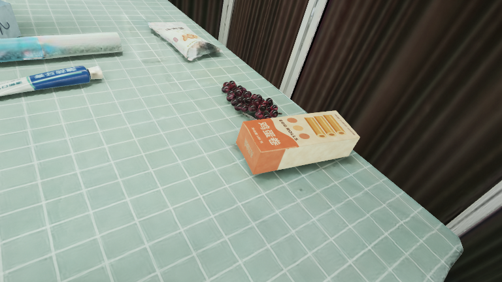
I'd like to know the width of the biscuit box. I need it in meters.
roughly 0.097 meters
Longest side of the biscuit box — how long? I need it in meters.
roughly 0.227 meters
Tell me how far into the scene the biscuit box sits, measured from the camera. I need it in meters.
roughly 0.455 meters
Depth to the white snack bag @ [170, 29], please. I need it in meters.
roughly 0.776 meters
